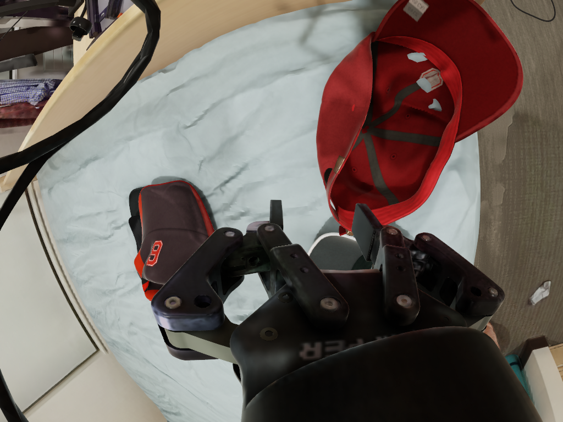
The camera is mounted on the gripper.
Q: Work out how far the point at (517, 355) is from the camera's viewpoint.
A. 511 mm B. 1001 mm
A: B.
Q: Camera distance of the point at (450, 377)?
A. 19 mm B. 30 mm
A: B.
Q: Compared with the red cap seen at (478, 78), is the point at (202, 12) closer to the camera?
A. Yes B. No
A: B.
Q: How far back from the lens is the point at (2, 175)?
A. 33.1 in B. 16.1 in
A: A.
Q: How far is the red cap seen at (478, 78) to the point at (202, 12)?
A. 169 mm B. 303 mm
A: B.
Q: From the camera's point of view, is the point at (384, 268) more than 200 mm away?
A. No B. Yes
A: A.
